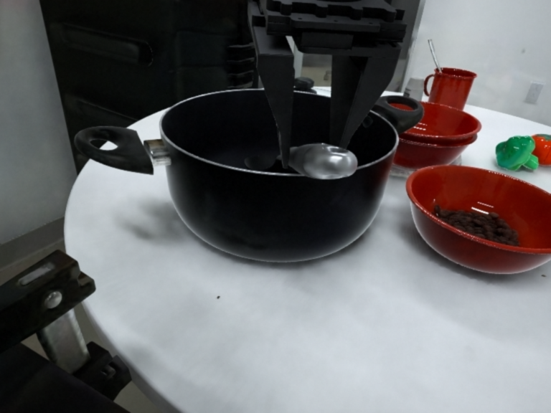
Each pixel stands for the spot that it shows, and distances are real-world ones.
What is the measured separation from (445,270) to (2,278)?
1493 mm

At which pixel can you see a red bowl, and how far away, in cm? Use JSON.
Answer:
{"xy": [461, 183], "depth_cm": 43.7}

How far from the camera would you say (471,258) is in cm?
33.2

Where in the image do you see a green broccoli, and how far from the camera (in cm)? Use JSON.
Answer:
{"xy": [520, 148], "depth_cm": 53.9}

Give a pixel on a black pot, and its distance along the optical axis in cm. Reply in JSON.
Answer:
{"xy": [219, 173], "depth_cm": 29.2}

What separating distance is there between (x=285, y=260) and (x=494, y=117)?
70.4 centimetres

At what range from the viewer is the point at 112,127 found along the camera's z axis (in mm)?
334

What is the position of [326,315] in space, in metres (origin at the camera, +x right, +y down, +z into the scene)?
(0.042, 0.091, 0.302)

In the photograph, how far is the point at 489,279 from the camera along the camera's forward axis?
1.153ft

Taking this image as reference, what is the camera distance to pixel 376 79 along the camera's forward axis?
0.717ft

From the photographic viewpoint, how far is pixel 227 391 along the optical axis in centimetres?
24.3

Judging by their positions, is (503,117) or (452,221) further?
(503,117)

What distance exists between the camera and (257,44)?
0.212 meters

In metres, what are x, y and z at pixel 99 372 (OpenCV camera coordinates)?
(-0.113, 0.107, 0.234)

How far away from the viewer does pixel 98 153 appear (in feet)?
0.936

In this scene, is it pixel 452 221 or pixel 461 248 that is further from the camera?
pixel 452 221

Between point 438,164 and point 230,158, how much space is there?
29.2 cm

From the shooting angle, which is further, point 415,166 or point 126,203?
point 415,166

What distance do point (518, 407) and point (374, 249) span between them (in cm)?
17.4

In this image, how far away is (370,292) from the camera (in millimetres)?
328
